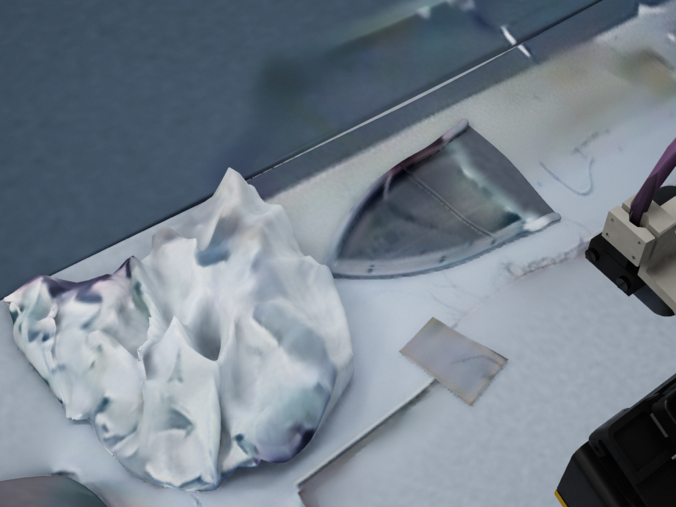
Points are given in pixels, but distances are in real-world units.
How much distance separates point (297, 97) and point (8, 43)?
1.035 ft

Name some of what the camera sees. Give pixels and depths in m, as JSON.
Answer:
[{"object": "grey iron soleplate", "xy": [459, 175], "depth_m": 1.096}, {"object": "grey paper slip", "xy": [458, 366], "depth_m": 0.955}, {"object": "crumpled white cloth", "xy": [226, 301], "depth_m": 0.932}]

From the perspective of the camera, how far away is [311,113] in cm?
116.4

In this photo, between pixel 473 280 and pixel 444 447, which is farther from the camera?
pixel 473 280

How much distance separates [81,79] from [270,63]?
7.56 inches

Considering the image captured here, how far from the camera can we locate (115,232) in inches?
41.92

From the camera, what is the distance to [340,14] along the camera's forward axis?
1266 millimetres

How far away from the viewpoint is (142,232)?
105.7 centimetres

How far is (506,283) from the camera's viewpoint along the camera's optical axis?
1014 mm

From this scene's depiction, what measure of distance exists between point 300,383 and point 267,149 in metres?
0.319

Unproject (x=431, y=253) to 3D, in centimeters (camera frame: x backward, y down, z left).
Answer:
(-103.5, 0.0, -8.1)

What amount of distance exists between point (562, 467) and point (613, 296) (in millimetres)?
176

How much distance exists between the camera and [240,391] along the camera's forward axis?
91.5cm

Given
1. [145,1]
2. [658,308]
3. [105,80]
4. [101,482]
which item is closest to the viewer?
[658,308]

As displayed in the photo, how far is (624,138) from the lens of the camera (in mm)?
1128

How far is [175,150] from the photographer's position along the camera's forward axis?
1.133 m

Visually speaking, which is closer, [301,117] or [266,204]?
[266,204]

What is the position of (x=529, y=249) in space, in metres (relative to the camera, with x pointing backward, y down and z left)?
(-1.038, -0.003, -0.167)
